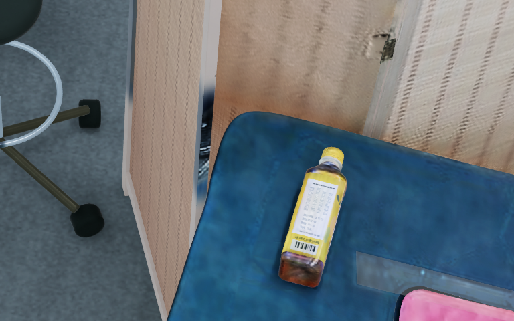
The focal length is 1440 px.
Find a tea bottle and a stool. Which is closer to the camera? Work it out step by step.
Tea bottle: at (304, 241), depth ≈ 191.0 cm
Stool: at (88, 114), depth ≈ 296.7 cm
Compare the depths: 191.0 < 296.7
Closer: tea bottle
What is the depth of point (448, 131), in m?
2.31
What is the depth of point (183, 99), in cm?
212.8
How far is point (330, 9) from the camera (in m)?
2.10
